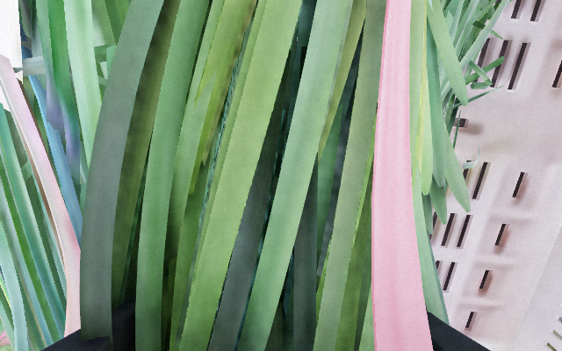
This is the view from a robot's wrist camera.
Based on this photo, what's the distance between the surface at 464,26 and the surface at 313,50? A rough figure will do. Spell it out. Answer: Nine centimetres
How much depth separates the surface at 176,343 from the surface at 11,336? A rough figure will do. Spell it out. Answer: Four centimetres
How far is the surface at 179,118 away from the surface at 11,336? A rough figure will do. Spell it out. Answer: Thirteen centimetres
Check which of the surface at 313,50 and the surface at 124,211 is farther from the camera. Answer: The surface at 124,211
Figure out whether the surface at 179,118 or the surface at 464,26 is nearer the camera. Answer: The surface at 179,118
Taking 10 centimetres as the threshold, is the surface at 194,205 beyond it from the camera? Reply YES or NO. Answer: NO
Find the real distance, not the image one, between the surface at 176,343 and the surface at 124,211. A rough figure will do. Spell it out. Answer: Four centimetres
